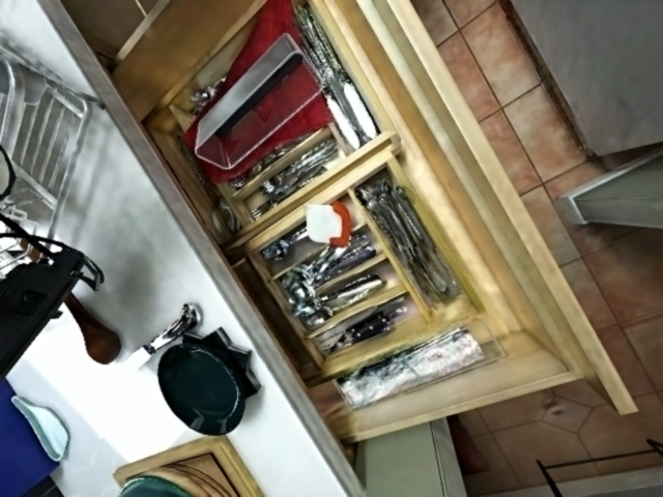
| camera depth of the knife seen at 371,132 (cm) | 38.9 |
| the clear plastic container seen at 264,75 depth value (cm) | 31.5 |
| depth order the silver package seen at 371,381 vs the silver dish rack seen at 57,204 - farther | silver package |
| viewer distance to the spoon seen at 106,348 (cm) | 37.2 |
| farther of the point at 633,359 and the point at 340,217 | point at 633,359 |
